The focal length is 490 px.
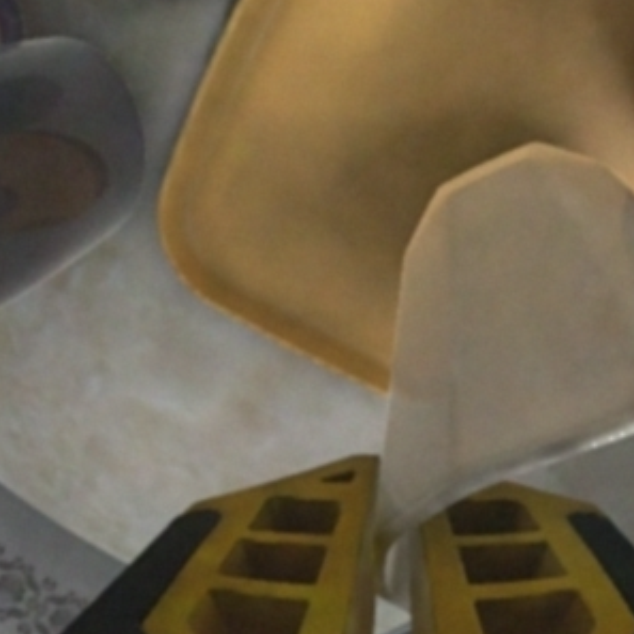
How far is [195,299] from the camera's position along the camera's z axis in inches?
8.16

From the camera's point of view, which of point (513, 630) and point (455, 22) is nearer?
point (513, 630)

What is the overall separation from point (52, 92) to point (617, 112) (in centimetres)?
18.1

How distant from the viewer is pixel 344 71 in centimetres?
14.2

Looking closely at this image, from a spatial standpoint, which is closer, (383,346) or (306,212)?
(306,212)

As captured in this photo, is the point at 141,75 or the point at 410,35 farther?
the point at 141,75

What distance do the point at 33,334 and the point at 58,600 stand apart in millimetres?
310

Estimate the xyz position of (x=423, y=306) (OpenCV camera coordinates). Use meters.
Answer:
(0.020, -0.002, 0.089)

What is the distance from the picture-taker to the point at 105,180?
153 millimetres

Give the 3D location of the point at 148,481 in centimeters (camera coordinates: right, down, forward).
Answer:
(-10.9, 10.7, 29.6)

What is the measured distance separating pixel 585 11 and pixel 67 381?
30.0 cm

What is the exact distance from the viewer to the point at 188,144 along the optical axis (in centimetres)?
15.6

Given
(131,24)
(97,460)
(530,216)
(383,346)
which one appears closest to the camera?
(530,216)

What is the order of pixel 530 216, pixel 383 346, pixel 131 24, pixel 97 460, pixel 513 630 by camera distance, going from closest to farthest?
pixel 513 630 → pixel 530 216 → pixel 131 24 → pixel 383 346 → pixel 97 460

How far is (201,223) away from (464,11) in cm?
12.0

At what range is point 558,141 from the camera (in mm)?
139

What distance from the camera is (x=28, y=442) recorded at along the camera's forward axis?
1.035 ft

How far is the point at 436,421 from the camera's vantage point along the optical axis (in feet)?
0.209

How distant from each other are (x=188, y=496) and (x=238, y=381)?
0.380 feet

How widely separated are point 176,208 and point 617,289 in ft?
0.508

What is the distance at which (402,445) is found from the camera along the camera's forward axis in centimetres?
7.0

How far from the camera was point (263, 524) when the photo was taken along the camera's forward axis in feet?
0.225

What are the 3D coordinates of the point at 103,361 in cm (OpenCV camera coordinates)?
(-11.1, 2.6, 24.3)
